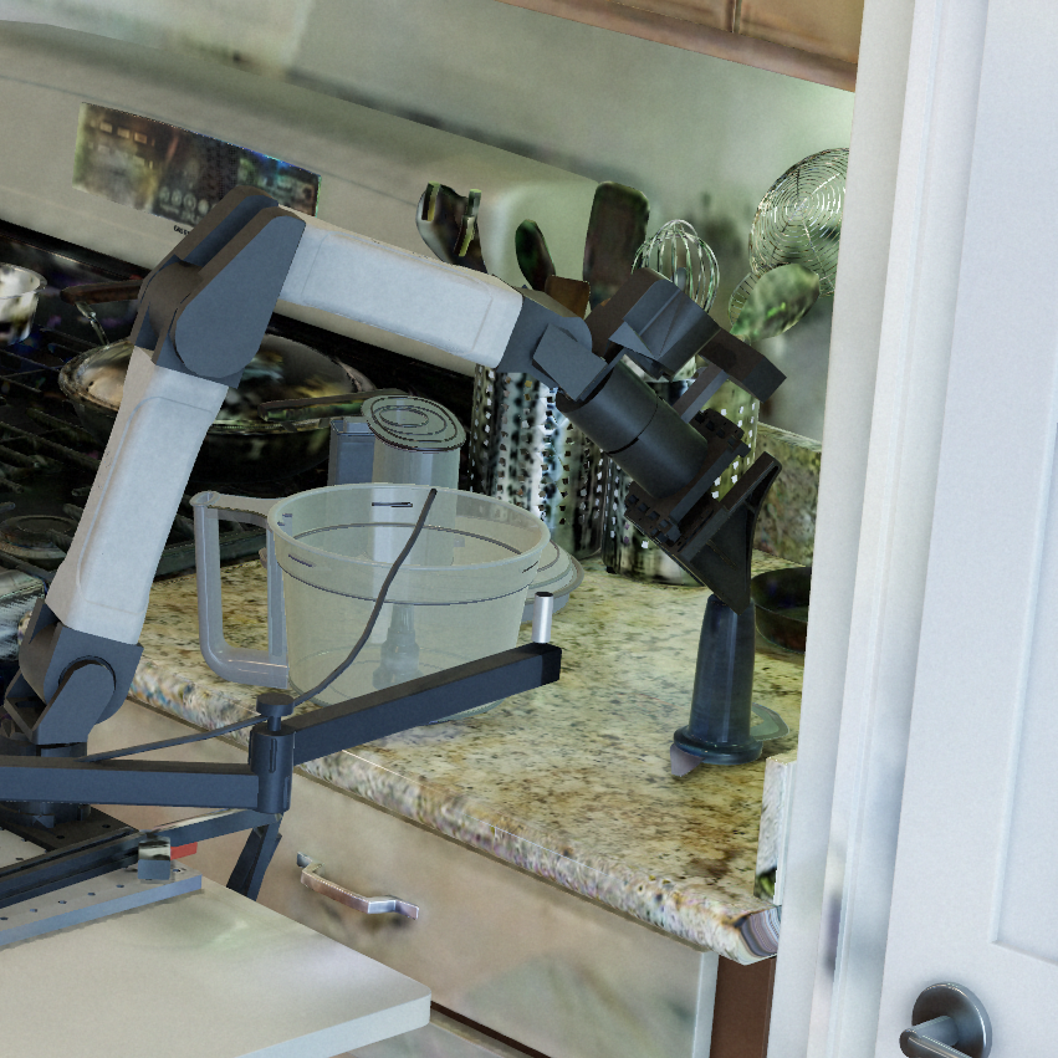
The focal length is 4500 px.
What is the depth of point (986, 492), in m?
2.812
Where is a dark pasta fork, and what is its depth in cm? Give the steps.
Position in the image: (450, 236)
Opposite edges: (417, 230), (477, 226)
Size in the image = sqrt((477 - 417)**2 + (230 - 226)**2) = 60 px
Actual size ~ 5.0 cm
Depth = focal length * actual size / size in the image = 4500 * 5.0 / 60 = 375.0 cm
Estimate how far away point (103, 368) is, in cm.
381.4
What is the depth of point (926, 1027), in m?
2.877
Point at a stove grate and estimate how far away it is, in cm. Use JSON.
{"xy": [46, 445], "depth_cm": 388.7}
